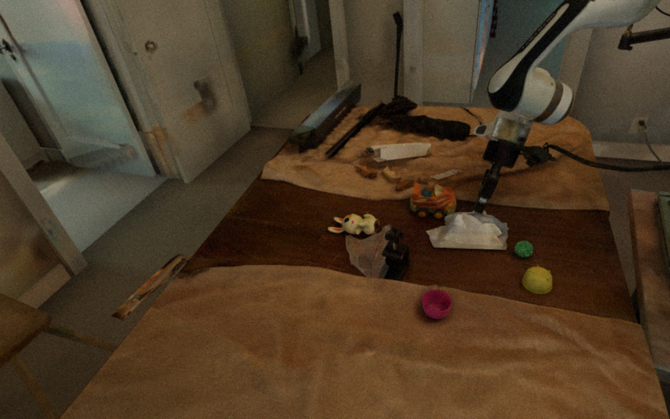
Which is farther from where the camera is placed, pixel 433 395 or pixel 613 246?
pixel 613 246

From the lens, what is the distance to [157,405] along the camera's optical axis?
76.5 cm

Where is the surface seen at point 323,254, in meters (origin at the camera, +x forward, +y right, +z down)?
(1.041, -0.030, 0.114)

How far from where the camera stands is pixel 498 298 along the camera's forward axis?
86.8 cm

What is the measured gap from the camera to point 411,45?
2.507 meters

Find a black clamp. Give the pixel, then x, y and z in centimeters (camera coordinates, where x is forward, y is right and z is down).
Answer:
[398, 253], at (91.2, 13.9, 9.7)

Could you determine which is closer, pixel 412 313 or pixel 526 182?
pixel 412 313

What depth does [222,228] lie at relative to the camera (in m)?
1.173

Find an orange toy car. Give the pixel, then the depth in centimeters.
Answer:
(428, 200), 109.2 centimeters

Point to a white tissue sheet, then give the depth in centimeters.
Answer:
(488,228), 101.8 centimeters

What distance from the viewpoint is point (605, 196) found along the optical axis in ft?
3.569

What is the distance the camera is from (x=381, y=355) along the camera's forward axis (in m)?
0.795

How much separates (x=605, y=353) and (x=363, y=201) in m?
0.671

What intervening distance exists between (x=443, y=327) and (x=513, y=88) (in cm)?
50.7

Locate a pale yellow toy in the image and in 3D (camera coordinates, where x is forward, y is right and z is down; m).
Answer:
(372, 224), at (1.041, 0.095, 0.037)

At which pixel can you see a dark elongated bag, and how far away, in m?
(430, 124), 1.402 m

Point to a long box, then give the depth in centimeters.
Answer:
[306,133], 139.6 centimeters

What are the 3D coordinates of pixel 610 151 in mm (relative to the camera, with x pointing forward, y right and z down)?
(2477, 1649, -346)

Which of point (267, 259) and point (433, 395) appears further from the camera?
point (267, 259)

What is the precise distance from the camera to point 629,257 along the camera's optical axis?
1.881 metres

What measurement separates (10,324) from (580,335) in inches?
50.96

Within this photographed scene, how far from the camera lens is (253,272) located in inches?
38.23

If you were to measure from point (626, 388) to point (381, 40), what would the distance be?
2320 millimetres
